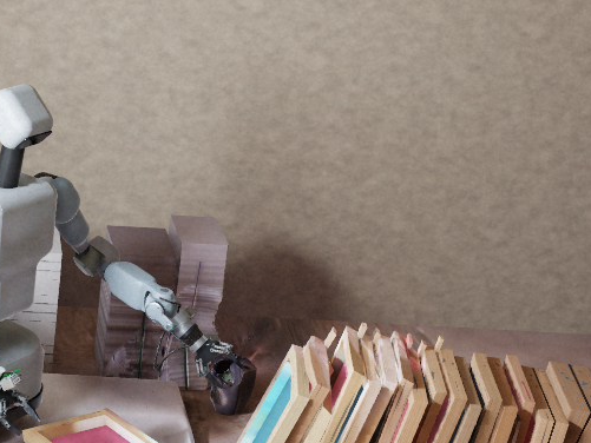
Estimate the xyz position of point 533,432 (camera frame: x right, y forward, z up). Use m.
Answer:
(0.670, 4.266, -0.595)

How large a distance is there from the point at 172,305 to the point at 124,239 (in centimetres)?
70.0

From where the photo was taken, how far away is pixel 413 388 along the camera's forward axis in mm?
4285

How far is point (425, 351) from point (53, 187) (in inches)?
47.23

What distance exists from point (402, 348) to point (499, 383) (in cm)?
30.3

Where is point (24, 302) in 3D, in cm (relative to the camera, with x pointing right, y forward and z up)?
(-77.0, 426.7, -22.9)

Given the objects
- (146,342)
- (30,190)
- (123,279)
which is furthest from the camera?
(146,342)

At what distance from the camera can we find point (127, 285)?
4444mm

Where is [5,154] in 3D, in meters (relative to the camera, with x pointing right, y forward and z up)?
(-0.788, 4.089, 0.181)

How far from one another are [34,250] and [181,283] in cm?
83.9

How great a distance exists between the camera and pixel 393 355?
443.5 cm

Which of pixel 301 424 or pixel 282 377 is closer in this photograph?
pixel 301 424

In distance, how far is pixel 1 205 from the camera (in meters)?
4.035

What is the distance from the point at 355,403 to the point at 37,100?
4.180 ft

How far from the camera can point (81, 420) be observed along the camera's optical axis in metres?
4.546

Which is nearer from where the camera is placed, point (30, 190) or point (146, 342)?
point (30, 190)

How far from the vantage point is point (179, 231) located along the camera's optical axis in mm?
5004

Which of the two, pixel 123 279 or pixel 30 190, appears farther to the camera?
pixel 123 279

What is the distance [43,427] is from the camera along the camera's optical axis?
14.662ft

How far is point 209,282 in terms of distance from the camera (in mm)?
4979

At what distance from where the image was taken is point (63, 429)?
449.9cm

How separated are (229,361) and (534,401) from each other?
45.25 inches

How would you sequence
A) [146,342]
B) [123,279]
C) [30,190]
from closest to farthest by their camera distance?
[30,190]
[123,279]
[146,342]
